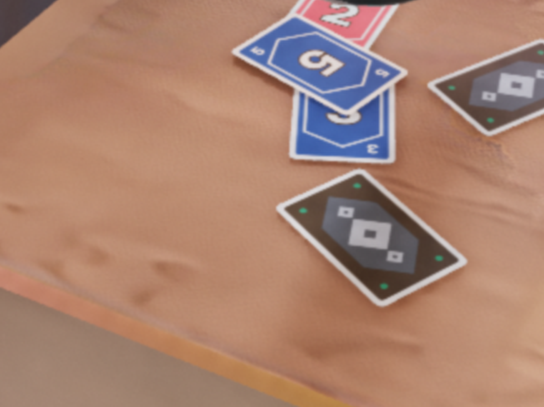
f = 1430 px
<question>How far is the dark brown card at (360, 233) from me, looking through this camera?
A) 44.1 cm B) 68.2 cm C) 28.5 cm</question>
<answer>B)</answer>
<question>Estimate how far from the lens the blue card at (326, 135) is.
A) 326.7 cm B) 73.8 cm C) 155.3 cm</question>
<answer>B)</answer>
<question>Please identify which of pixel (110, 37) and pixel (55, 309) is nearest the camera.
A) pixel (110, 37) B) pixel (55, 309)</question>
<answer>B)</answer>
<question>What's the depth to pixel (288, 127)?
A) 74.6 cm B) 150.2 cm</question>
<answer>A)</answer>
<question>distance camera pixel (150, 303)
A) 25.6 cm B) 64.9 cm C) 103.4 cm D) 40.8 cm</question>
<answer>B)</answer>
<question>Estimate, in the real 3D scene, the distance from the blue card at (326, 135) to pixel (110, 37).
A) 14.6 cm B) 78.9 cm C) 25.7 cm D) 45.0 cm</question>
<answer>A)</answer>
<question>I need to know: is pixel (127, 313) nearer the camera than pixel (14, 65) is?
A) No B) Yes</question>
<answer>B)</answer>
<question>what depth is pixel (17, 309) at
A) 14.7 cm B) 147.5 cm C) 31.7 cm D) 68.4 cm</question>
<answer>D)</answer>
